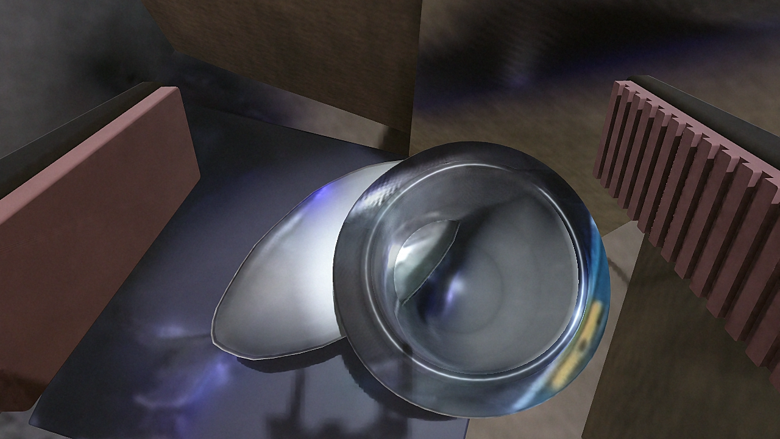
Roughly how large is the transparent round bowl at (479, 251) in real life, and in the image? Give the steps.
True size ≈ 34.1 cm
Edge pixels: (275, 223), (608, 318)
Size in the image = √((608 - 275)² + (318 - 223)²) = 346 px
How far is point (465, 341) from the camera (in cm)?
51.0
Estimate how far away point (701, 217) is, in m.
0.064
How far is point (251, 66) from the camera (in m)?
1.066
